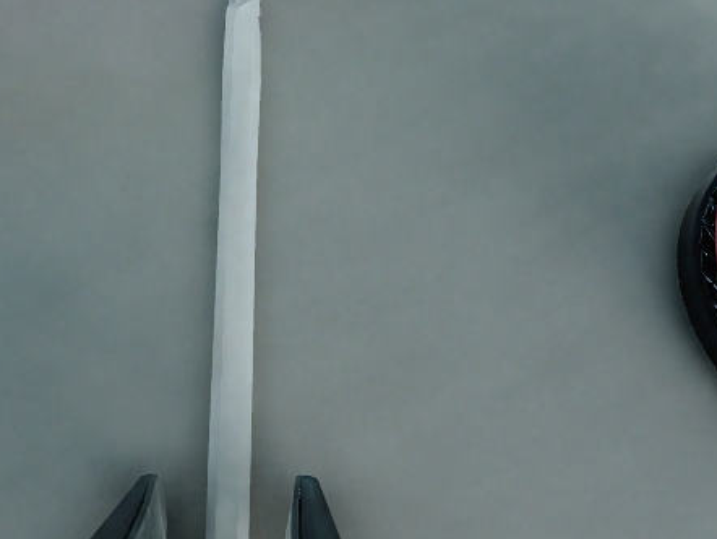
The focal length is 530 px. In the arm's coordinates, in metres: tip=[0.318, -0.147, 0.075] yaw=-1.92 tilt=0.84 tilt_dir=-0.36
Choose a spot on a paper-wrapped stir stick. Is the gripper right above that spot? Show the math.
Paper-wrapped stir stick: at (244, 31)
Where the gripper would land: (228, 499)
Error right in the picture ≈ 0.001 m
Error up in the picture ≈ 0.120 m
Picture right, in the arm's axes = (cos(yaw), sin(yaw)) = (cos(-1.92), sin(-1.92)) = (-0.342, -0.940)
Picture up, in the arm's axes = (-sin(yaw), cos(yaw)) = (0.940, -0.342)
Move = error right × picture right + error up × picture up = 0.001 × (-0.342, -0.940) + 0.120 × (0.940, -0.342) = (0.112, -0.042) m
Goal = tip + move = (0.318, -0.147) + (0.112, -0.042) = (0.430, -0.189) m
Distance to move = √(0.112² + (-0.042)²) = 0.120 m
Lined up (within 0.02 m)? 0.120 ≥ 0.02, so no
